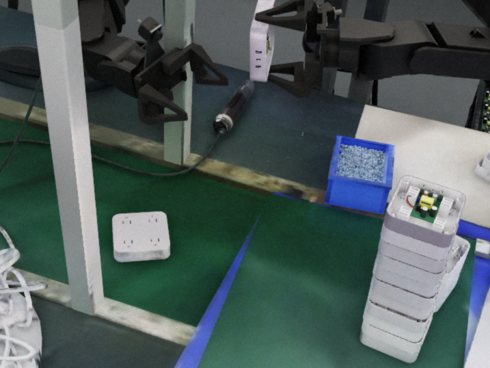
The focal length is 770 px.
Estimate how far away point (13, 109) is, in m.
1.55
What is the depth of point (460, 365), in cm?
118.6
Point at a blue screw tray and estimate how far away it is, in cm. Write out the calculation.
Location: (372, 193)
Edges: (329, 169), (392, 180)
Span in pixels = √((392 - 329)² + (180 - 169)²) = 64 px
Real span ≈ 11.5 cm
Distance from the camera = focal length · real span / span in pixels = 770 · 11.5 / 64 = 138.4 cm
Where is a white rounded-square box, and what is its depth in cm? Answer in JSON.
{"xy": [262, 38], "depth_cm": 108.3}
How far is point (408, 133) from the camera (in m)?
1.62
